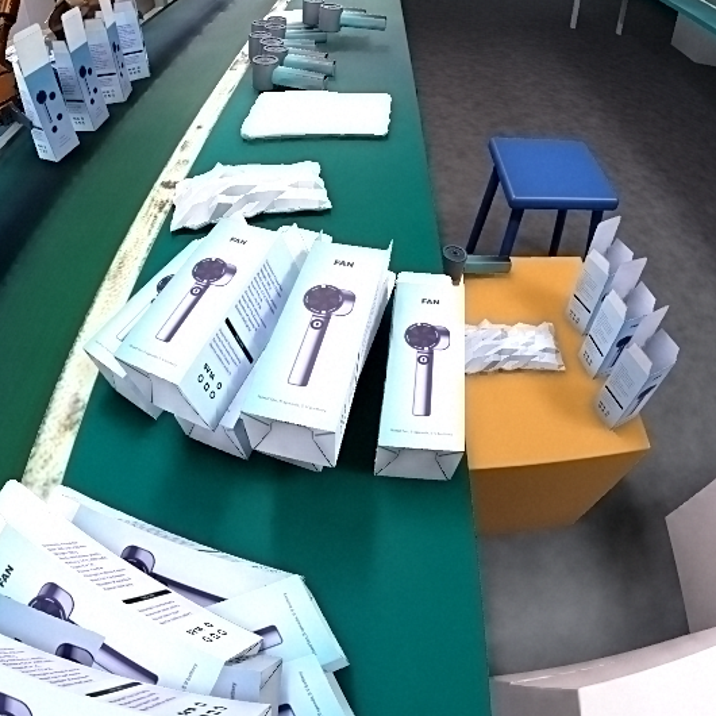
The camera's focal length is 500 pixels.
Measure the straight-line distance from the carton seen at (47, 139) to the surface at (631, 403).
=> Around 39.2 in
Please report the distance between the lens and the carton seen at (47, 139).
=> Around 24.9 in
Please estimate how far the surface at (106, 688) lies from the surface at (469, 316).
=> Around 32.4 in
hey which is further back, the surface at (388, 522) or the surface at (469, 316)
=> The surface at (469, 316)
